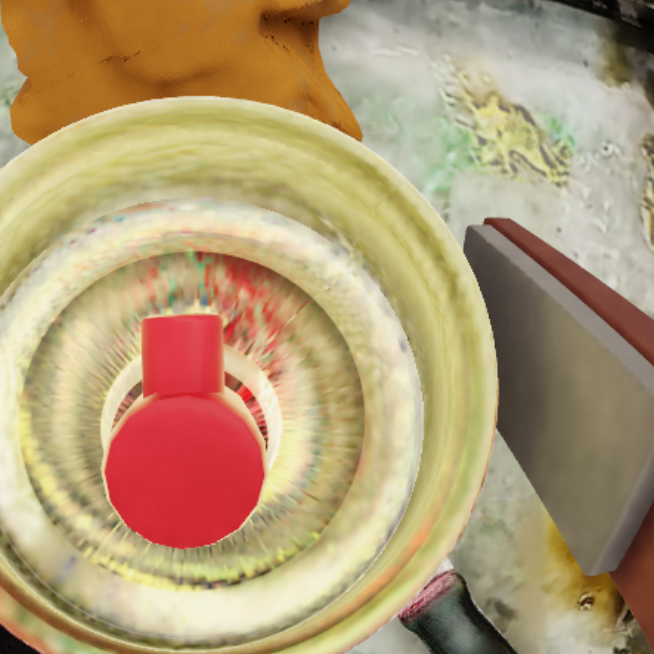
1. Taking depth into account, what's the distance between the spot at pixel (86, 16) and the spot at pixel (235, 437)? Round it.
15 cm
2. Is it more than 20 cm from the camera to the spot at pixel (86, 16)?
no
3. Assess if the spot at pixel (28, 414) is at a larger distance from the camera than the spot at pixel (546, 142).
no
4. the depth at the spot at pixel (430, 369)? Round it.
5 cm
